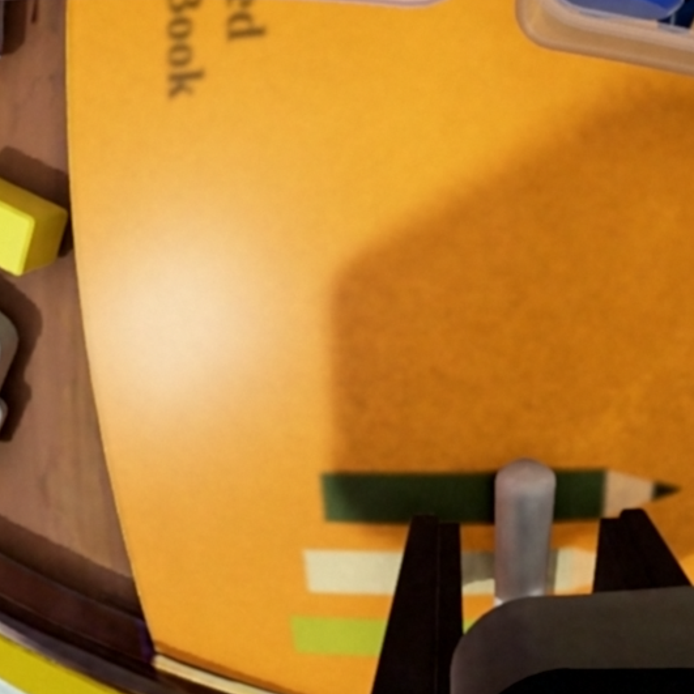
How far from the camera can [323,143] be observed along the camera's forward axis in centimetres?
9.7

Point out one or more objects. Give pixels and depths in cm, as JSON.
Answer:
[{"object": "whitish stick", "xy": [519, 540], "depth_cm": 10.1}]

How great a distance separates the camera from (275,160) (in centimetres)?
9.9

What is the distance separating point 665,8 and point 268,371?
0.076m

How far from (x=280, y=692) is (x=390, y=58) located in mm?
117

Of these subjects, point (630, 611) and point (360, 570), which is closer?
point (630, 611)

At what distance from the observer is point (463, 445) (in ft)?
0.352

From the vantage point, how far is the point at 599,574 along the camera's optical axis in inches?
3.72

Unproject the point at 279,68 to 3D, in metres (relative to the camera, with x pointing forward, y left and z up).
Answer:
(0.095, 0.011, 0.040)

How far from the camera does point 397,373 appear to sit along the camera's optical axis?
0.346 feet

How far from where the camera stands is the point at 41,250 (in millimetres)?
108

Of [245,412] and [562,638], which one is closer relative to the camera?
[562,638]

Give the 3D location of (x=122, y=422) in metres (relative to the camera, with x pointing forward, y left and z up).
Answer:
(0.115, 0.038, -0.013)

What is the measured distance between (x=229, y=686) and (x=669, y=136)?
12.6 cm

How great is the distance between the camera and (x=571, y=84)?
0.293ft

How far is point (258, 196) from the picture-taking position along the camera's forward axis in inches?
3.96

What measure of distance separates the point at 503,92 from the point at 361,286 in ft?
0.115
